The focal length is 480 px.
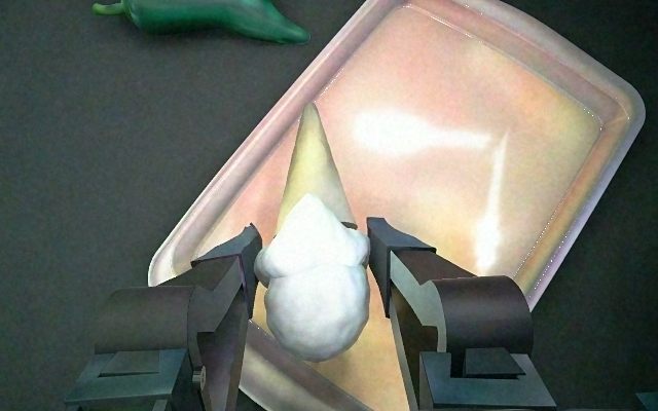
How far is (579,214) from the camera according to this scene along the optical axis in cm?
21.9

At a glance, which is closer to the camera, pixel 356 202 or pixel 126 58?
pixel 356 202

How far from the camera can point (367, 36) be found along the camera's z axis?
255mm

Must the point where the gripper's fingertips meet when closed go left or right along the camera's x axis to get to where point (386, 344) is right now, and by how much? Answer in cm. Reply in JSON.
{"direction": "right", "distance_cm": 3.1}

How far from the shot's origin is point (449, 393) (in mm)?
90

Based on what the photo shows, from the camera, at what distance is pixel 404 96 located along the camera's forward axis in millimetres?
246

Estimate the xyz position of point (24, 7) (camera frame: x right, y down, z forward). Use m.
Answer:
(-0.167, -0.108, 0.265)

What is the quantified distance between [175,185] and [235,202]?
32mm

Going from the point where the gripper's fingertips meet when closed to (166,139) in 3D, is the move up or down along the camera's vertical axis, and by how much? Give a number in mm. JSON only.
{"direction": "up", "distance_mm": 48}

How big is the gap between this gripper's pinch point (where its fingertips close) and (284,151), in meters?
0.075

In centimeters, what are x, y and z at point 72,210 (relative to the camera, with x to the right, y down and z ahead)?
(-12.4, 0.2, 23.4)

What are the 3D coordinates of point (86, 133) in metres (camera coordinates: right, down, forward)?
(-0.122, -0.037, 0.244)

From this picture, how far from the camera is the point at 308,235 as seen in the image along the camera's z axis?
0.501ft

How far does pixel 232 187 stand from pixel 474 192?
116 millimetres

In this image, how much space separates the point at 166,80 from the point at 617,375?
0.841 feet

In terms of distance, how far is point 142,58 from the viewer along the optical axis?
0.839 ft

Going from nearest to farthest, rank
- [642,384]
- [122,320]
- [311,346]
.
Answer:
[122,320], [311,346], [642,384]

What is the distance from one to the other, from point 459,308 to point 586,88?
0.188m

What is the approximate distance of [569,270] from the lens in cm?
22.4

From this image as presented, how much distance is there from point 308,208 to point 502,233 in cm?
11.3

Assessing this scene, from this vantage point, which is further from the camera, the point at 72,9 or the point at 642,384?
the point at 72,9

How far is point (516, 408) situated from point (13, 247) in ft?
0.761

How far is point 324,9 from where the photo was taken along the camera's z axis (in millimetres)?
263

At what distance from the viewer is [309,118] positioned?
0.609 ft

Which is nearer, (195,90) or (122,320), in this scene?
(122,320)

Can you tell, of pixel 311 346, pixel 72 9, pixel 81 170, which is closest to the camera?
pixel 311 346

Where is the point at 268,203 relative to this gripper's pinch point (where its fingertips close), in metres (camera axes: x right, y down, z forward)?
(-0.024, -0.016, 0.053)
